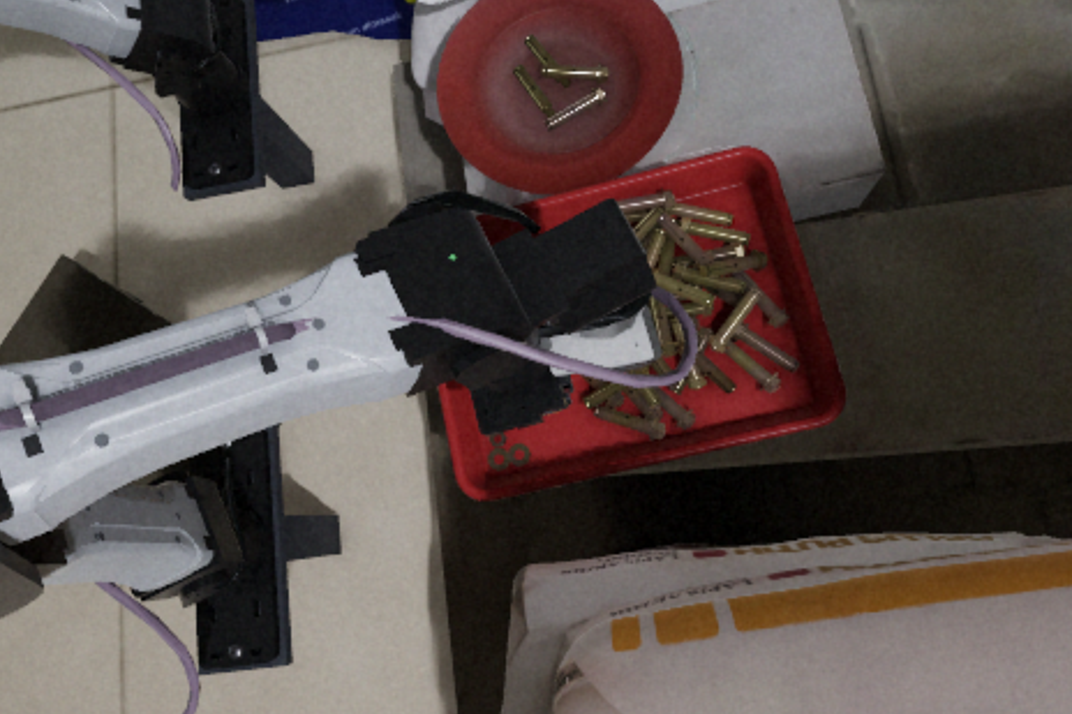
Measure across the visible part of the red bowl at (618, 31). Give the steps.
Physical span: about 21.9 cm
Edges: (439, 105), (681, 58)
Span in the image = sqrt((681 - 439)^2 + (105 - 58)^2) = 247 px
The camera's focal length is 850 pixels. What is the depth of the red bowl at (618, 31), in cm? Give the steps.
Distance from the camera = focal length * physical span / span in the image = 850 * 21.9 / 247 = 75.4 cm
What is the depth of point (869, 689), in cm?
37.7
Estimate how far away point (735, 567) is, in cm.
53.4
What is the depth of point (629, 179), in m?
0.713
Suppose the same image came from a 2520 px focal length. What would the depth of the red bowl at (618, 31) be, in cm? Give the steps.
Distance from the camera = focal length * physical span / span in the image = 2520 * 21.9 / 247 = 223.4 cm
